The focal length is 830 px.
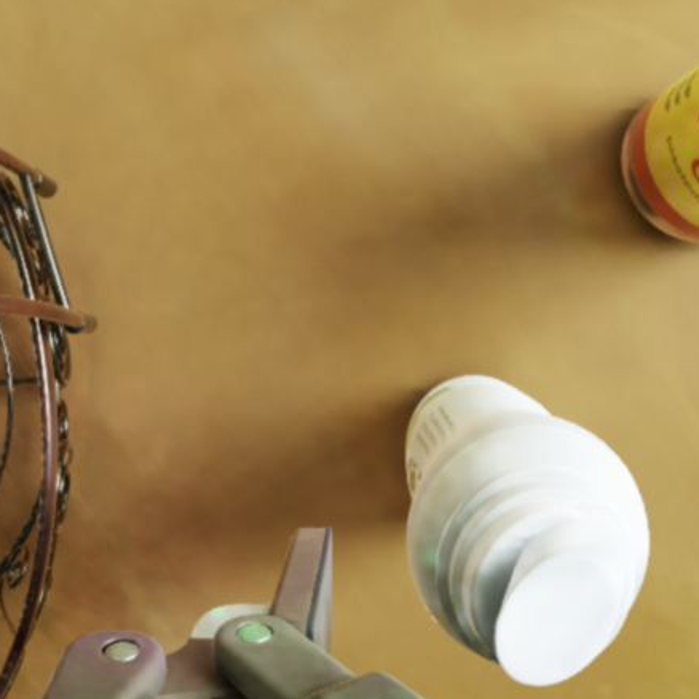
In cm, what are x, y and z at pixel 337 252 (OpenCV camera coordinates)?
(-0.5, -3.8, 32.7)

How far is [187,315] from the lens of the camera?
1.088ft

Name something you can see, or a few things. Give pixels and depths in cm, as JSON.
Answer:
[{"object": "white spray bottle", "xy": [573, 556], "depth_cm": 12.2}, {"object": "wire basket", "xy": [53, 497], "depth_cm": 21.8}]

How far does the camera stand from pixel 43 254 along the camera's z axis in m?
0.213

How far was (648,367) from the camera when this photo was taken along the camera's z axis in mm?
320

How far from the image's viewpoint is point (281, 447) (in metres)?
0.330

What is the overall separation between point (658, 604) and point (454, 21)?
0.847ft

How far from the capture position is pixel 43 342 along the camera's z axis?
0.215 m

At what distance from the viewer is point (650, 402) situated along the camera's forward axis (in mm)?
320

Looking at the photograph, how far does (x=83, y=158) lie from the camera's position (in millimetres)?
333

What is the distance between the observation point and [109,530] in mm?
336

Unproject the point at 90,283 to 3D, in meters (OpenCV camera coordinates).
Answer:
(-0.108, -0.029, 0.334)
